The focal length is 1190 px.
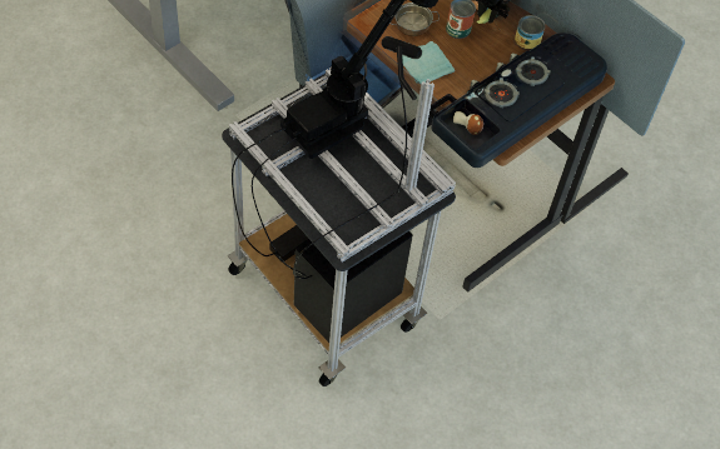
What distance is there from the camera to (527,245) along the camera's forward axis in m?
3.583

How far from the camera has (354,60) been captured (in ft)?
9.203

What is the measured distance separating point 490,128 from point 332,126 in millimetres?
389

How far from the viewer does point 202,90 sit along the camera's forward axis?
381.4 cm

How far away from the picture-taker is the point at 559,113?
299.8 centimetres

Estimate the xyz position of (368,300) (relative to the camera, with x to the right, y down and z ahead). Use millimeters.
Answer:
(23, 201, 3144)

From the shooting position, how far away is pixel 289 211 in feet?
9.289

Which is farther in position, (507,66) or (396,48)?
(507,66)

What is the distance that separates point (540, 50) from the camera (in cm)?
304.8

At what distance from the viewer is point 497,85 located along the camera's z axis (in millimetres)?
2971

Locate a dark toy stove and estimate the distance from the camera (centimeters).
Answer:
(525,80), 297.9 centimeters

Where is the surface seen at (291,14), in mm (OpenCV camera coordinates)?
(-183, -563, 3161)

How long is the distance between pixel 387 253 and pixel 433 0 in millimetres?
657

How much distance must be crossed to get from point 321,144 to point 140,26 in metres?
1.330

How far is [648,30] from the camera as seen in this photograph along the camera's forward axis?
2886 mm

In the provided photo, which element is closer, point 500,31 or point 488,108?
point 488,108

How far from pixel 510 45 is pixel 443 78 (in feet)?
0.692
